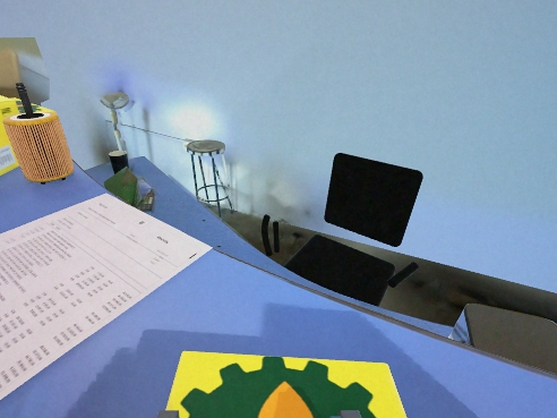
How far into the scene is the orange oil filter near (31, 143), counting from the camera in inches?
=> 14.6 inches.
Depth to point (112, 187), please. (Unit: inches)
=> 44.9 inches.
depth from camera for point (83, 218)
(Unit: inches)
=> 13.2 inches.
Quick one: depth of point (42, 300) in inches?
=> 9.0 inches.
